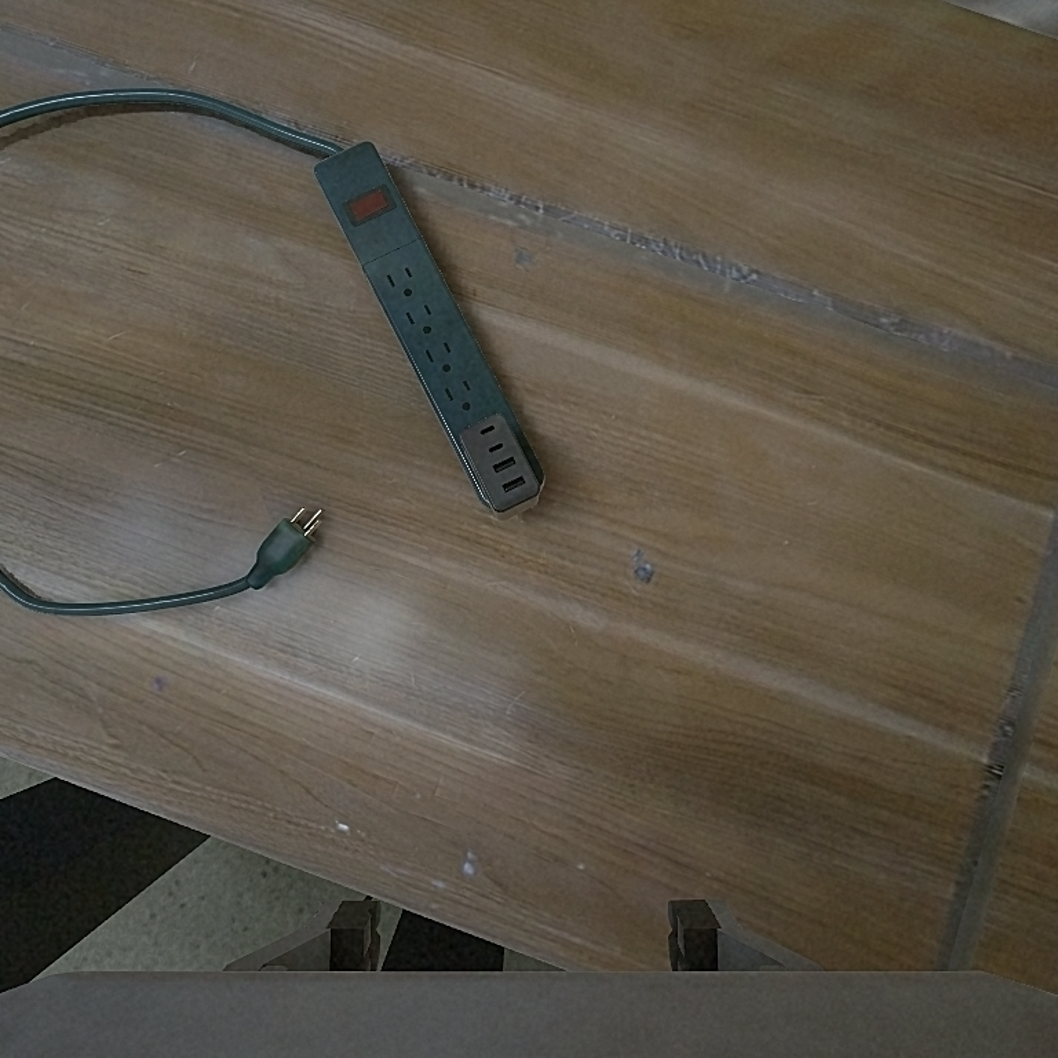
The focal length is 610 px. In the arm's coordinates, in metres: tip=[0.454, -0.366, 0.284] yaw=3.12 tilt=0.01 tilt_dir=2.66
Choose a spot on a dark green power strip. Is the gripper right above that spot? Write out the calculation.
Dark green power strip: pixel (379, 222)
Where the gripper would land: (522, 726)
Gap right in the picture ≈ -0.096 m
Gap up in the picture ≈ 0.332 m
Picture right, in the arm's axes = (cos(yaw), sin(yaw)) = (cos(3.12), sin(3.12)) = (-1.000, 0.022)
Picture up, in the arm's axes = (-sin(yaw), cos(yaw)) = (-0.022, -1.000)
Move = gap right × picture right + gap up × picture up = -0.096 × (-1.000, 0.022) + 0.332 × (-0.022, -1.000) = (0.089, -0.334) m
Goal = tip + move = (0.454, -0.366) + (0.089, -0.334) = (0.543, -0.700) m
Length of the move = √(0.089² + (-0.334)²) = 0.346 m
Lined up (within 0.02 m)? 0.346 ≥ 0.02, so no
